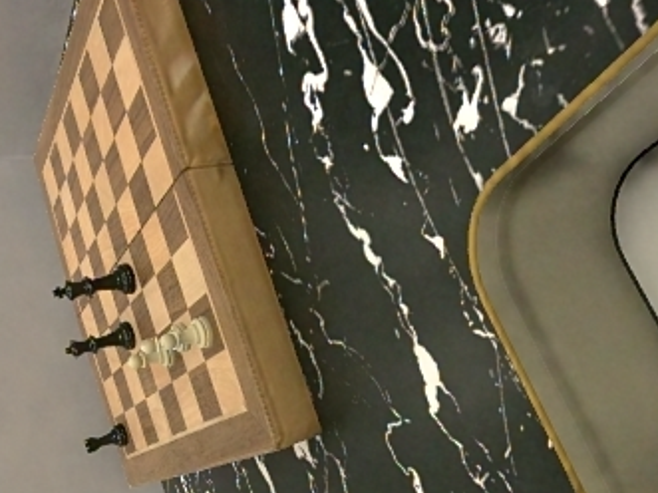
Q1. Please report the distance between the lens and the brown wooden chess board near (110, 197).
A1. 456 mm

Q2. Depth to the surface at (173, 38), please.
A2. 376 mm

Q3. Estimate the camera's range to the surface at (651, 295).
A3. 176 mm

